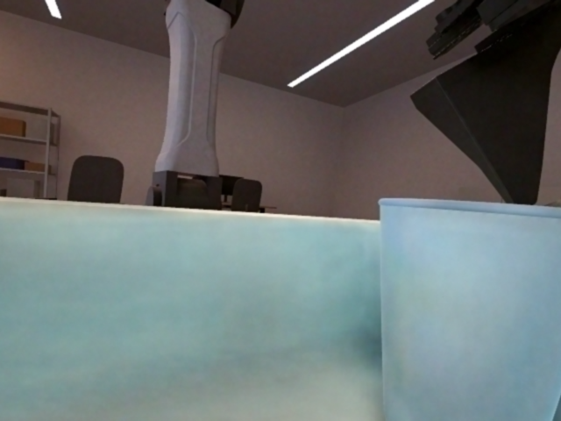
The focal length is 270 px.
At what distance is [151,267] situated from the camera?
8.8 cm

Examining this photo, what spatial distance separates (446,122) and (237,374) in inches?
6.00

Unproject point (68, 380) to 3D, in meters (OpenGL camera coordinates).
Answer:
(-0.063, -0.050, -0.076)

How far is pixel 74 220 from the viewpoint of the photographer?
0.258 ft

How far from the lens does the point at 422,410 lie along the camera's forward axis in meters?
0.067

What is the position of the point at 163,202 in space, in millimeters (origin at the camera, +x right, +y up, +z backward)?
(-128, 8, -286)

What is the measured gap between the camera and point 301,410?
3.33 inches

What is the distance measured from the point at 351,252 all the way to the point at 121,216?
96 mm

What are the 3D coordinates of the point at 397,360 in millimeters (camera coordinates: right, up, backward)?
(31, -41, -73)

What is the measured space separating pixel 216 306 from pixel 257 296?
0.053 ft

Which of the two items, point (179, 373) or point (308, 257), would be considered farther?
point (308, 257)

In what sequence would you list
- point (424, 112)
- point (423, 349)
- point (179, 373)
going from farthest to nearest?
1. point (424, 112)
2. point (179, 373)
3. point (423, 349)

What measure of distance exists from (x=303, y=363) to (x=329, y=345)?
16 millimetres

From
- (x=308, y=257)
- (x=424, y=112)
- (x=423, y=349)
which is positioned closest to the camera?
(x=423, y=349)

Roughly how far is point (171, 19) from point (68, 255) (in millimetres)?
329

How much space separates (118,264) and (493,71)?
0.188 m

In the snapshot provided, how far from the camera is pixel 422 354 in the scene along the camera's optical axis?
0.067m

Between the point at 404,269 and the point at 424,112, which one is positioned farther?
the point at 424,112

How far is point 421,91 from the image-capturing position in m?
0.145

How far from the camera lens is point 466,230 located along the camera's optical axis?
0.058 metres

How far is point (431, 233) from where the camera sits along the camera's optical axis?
0.063m

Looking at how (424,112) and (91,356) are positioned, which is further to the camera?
(424,112)

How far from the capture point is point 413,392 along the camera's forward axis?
0.227ft
